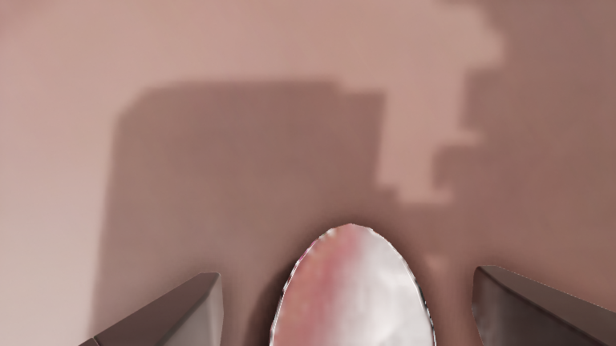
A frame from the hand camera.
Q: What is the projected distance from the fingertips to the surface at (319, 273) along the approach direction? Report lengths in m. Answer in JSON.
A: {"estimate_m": 0.006}
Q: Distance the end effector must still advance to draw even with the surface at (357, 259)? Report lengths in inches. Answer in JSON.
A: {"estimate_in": 0.3}
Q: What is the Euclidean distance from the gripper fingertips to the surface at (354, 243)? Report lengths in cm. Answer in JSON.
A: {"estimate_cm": 1.1}
